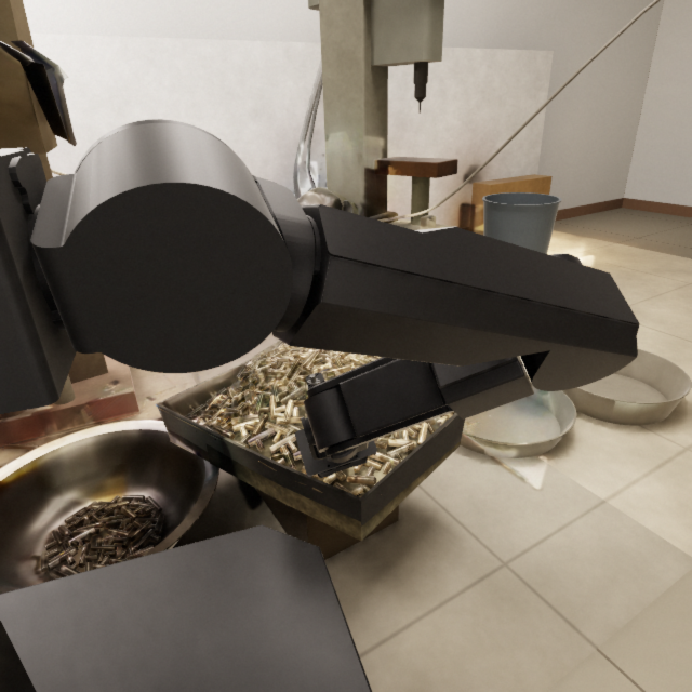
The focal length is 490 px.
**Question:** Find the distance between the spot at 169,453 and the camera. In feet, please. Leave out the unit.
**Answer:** 3.5

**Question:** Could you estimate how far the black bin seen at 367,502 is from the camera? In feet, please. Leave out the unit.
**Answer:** 2.3

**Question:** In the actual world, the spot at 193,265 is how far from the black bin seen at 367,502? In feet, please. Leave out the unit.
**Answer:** 1.8

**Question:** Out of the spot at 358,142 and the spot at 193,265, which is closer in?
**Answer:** spot at 193,265

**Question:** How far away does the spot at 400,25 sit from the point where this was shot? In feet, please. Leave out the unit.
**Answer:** 4.7

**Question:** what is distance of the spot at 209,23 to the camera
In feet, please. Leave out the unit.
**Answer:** 6.3

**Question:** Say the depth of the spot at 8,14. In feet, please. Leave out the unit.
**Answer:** 2.3

